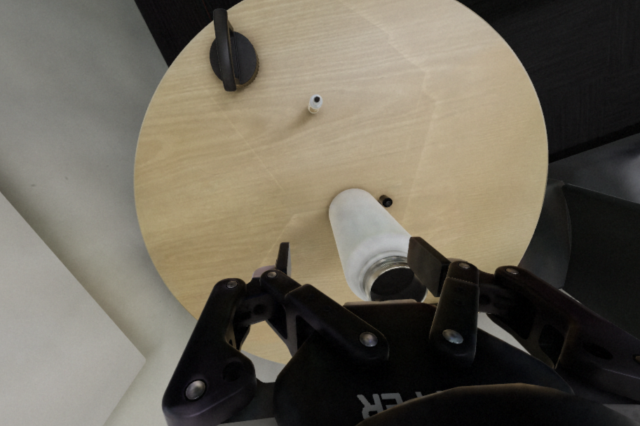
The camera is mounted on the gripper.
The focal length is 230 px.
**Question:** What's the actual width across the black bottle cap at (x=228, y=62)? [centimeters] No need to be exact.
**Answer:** The true width of the black bottle cap at (x=228, y=62) is 6 cm.

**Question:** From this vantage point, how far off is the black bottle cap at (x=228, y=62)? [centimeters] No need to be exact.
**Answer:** The black bottle cap at (x=228, y=62) sits 30 cm from the camera.

